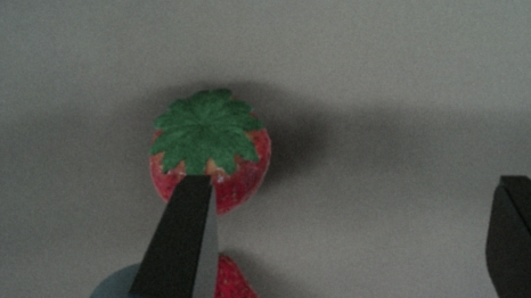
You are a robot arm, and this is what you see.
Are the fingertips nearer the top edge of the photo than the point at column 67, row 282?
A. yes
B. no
A

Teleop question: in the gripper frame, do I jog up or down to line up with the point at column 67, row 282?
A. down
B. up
A

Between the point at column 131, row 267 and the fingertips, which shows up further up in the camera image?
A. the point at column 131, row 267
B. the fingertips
B

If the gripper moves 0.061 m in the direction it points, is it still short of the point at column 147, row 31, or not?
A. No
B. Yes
A

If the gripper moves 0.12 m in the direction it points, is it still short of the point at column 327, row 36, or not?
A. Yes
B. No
B

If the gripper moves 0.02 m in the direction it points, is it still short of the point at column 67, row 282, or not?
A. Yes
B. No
A

